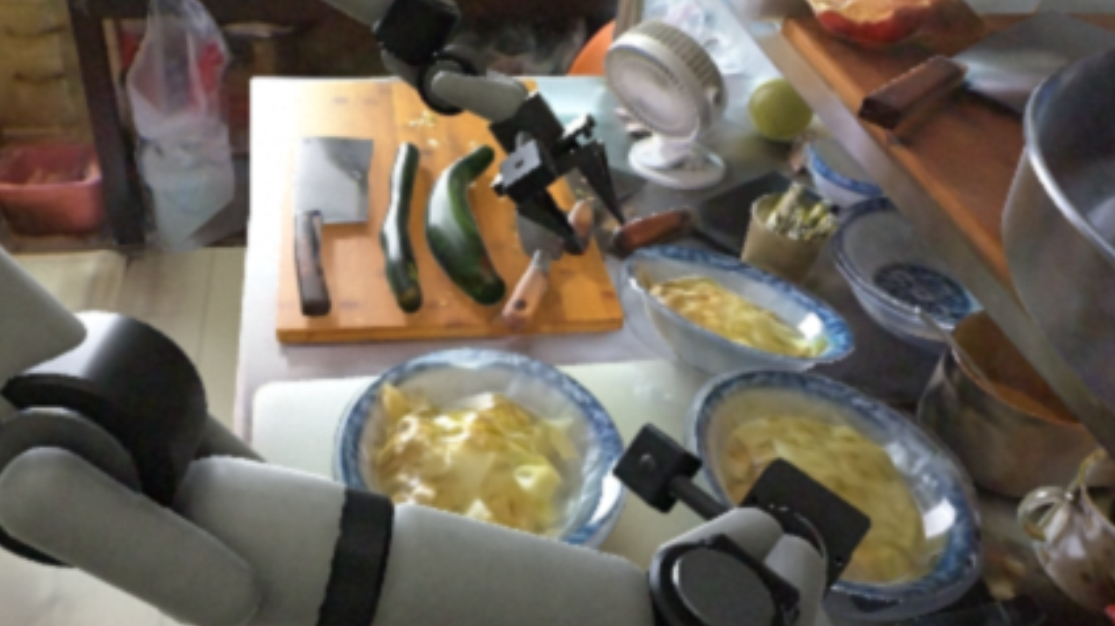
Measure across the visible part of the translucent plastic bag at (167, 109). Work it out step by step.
Physical size ≈ 19.3 cm
Edge pixels: (131, 111), (228, 107)
Size in the image = √((228 − 131)² + (111 − 107)²) = 97 px
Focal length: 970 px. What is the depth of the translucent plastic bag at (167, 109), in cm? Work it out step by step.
Depth = focal length × physical size / size in the image = 970 × 19.3 / 97 = 193.0 cm
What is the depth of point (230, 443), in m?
0.440
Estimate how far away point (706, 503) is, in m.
0.583
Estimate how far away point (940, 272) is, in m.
1.036
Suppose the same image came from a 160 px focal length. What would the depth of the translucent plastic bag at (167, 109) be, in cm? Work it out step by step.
Depth = focal length × physical size / size in the image = 160 × 19.3 / 97 = 31.8 cm
